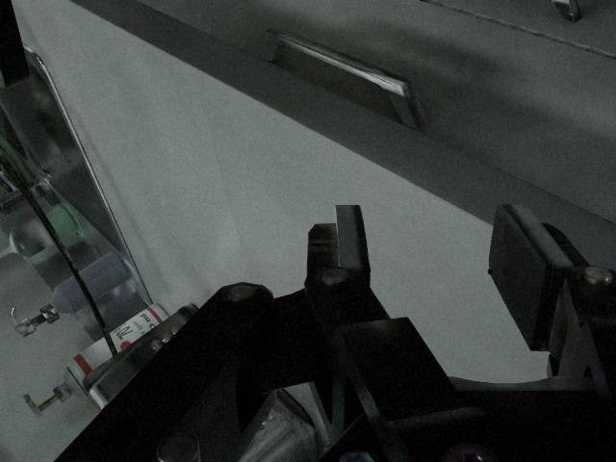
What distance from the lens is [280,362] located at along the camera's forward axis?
0.395 feet

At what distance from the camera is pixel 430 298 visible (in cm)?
39.2

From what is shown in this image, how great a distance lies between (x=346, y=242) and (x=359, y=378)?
0.181 feet

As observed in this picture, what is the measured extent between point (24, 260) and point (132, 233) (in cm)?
51.9

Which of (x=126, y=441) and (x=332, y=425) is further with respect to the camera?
(x=332, y=425)

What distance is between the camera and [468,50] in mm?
502

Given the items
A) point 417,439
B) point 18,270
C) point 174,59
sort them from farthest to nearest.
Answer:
point 18,270, point 174,59, point 417,439

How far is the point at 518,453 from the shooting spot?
3.38 inches

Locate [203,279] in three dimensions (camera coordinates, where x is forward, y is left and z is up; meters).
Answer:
(0.770, 0.128, -0.059)

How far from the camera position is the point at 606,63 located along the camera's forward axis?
0.464 meters

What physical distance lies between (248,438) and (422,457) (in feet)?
0.170

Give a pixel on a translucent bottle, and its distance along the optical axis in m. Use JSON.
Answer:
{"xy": [63, 298], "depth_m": 1.040}

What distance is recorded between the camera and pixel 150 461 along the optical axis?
0.274 ft

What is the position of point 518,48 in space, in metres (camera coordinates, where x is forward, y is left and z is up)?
(0.495, -0.165, 0.143)

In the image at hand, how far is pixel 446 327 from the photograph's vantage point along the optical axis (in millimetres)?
396

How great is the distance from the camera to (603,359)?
94 millimetres

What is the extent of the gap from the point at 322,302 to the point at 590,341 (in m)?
0.046

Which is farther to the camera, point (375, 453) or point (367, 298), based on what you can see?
point (367, 298)
